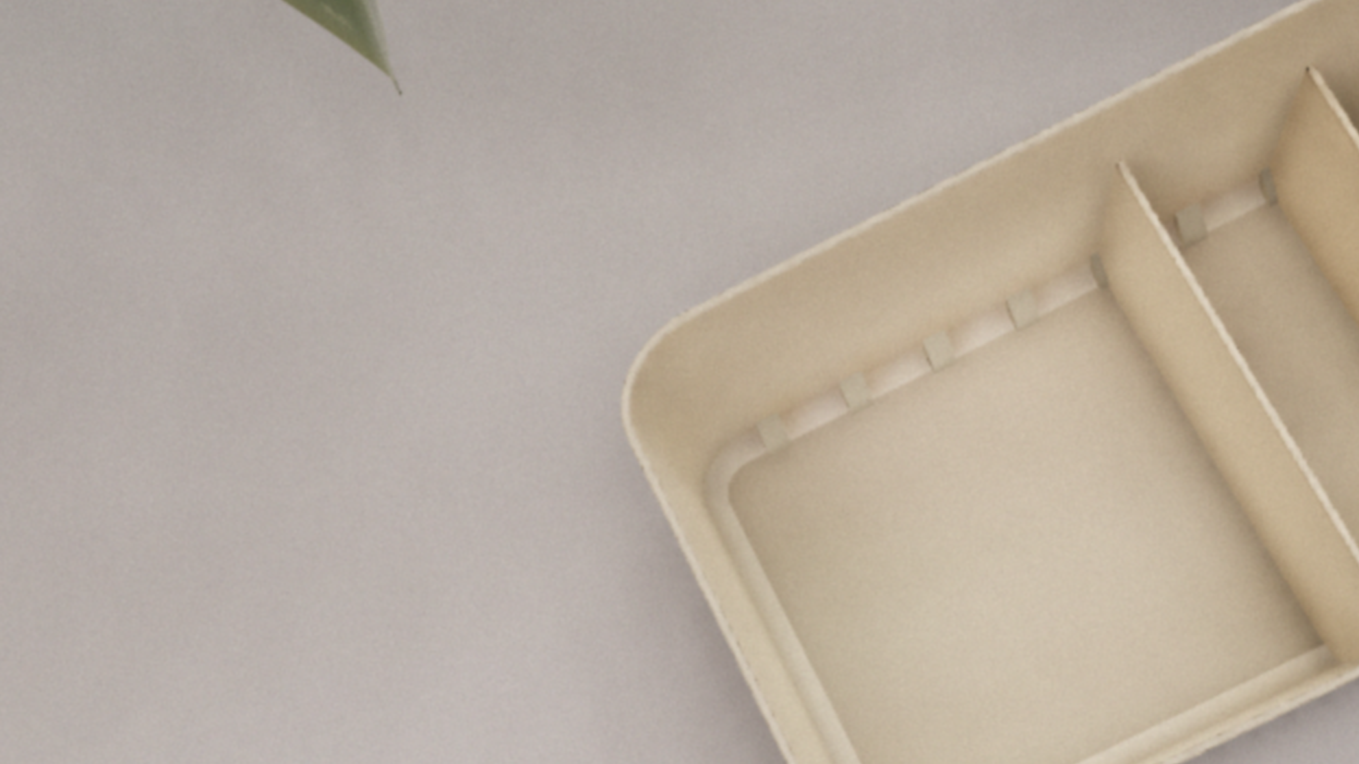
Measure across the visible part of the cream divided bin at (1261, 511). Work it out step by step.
Real size ≈ 15.9 cm
Edges: (1064, 120), (1345, 682)
Size in the image = √((1345 - 1064)² + (682 - 120)²) = 628 px
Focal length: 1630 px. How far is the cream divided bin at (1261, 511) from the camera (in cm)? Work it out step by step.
Depth = focal length × real size / size in the image = 1630 × 15.9 / 628 = 41.3 cm
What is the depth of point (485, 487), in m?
0.479
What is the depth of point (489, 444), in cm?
48.2
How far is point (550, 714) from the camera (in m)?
0.461
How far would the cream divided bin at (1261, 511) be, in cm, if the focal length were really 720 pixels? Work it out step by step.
Depth = focal length × real size / size in the image = 720 × 15.9 / 628 = 18.2 cm
